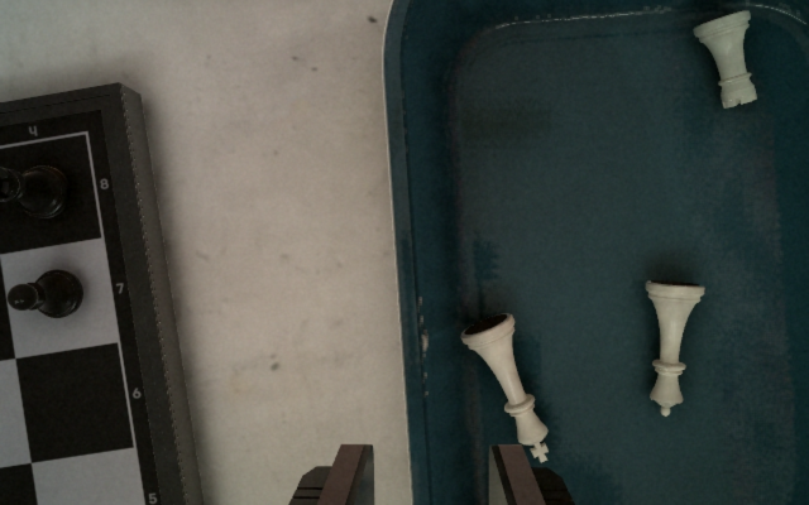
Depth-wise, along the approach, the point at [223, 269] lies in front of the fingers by 10 centimeters.
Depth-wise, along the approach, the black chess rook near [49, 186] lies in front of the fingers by 8 centimeters.
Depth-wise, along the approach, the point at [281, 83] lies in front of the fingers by 11 centimeters.
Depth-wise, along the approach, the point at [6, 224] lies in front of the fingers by 9 centimeters.
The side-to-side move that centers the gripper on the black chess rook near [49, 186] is 12 centimeters to the left.
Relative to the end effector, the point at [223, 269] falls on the left.
